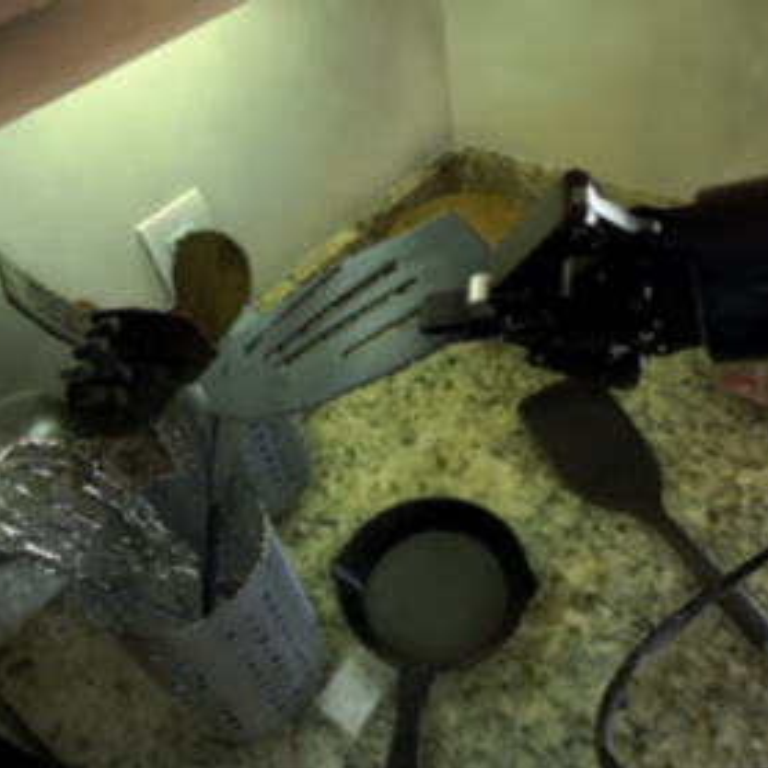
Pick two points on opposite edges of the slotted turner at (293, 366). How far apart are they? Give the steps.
Actual size ≈ 19.8 cm
Edge pixels: (188, 433), (488, 244)
Apparent size = √((488 - 188)² + (433 - 244)²) = 355 px
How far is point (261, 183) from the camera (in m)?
0.698
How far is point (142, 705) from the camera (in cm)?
57.3
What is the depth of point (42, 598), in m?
0.641
